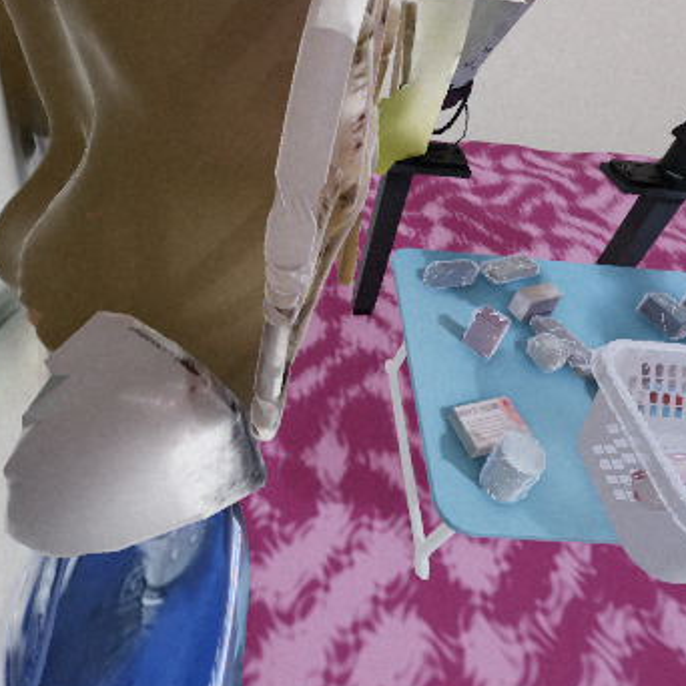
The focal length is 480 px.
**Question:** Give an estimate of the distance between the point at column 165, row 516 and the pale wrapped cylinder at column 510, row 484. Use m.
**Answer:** 0.401

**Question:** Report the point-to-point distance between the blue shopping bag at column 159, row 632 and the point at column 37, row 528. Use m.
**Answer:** 0.362

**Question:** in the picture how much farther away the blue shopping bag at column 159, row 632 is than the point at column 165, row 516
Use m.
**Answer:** 0.281

